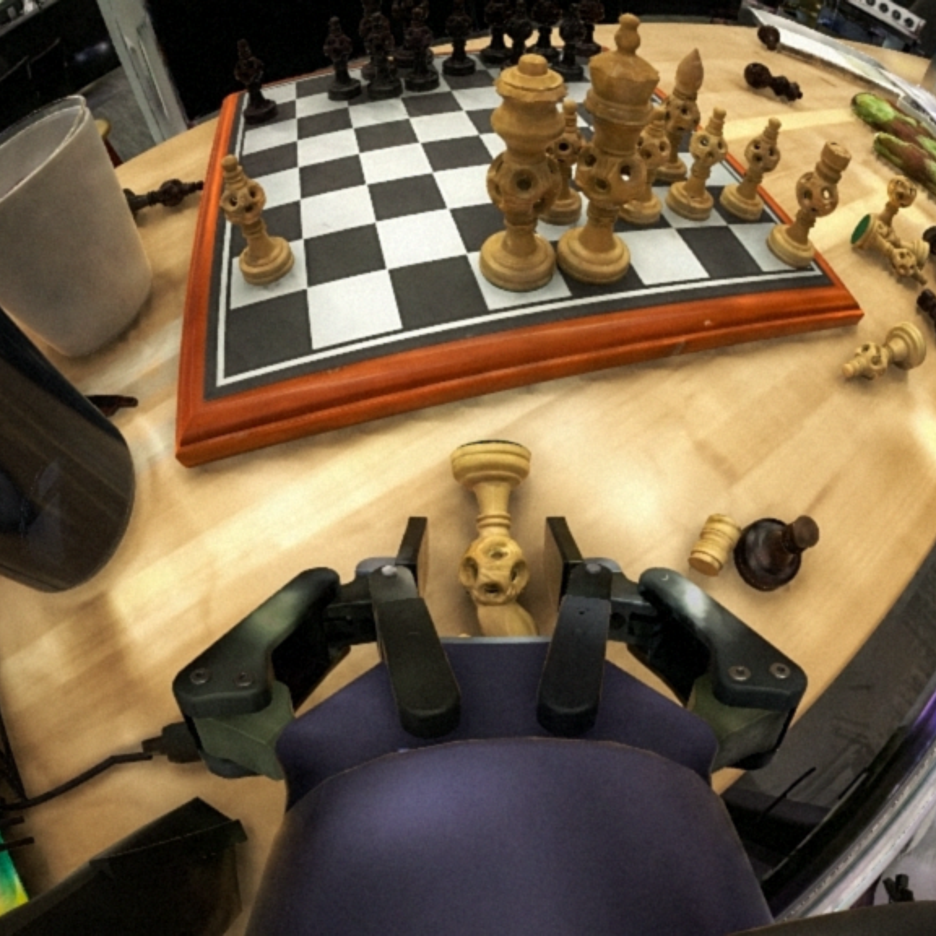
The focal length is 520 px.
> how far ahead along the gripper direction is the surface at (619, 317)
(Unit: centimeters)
6.3 cm
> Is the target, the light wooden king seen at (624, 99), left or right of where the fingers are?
Right
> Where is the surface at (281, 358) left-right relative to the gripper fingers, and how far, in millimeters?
Left: 88 mm
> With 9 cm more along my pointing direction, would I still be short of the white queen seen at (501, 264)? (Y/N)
N
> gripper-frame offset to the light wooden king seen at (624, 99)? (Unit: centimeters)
Right: 4.9 cm / up: 16.3 cm / forward: 1.1 cm
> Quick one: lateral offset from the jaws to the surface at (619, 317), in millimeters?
Right: 61 mm
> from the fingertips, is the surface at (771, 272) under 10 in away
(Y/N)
Y
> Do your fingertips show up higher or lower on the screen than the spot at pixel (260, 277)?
Lower
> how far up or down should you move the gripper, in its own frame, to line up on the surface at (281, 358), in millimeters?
Up: 63 mm
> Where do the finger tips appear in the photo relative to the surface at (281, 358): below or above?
Below
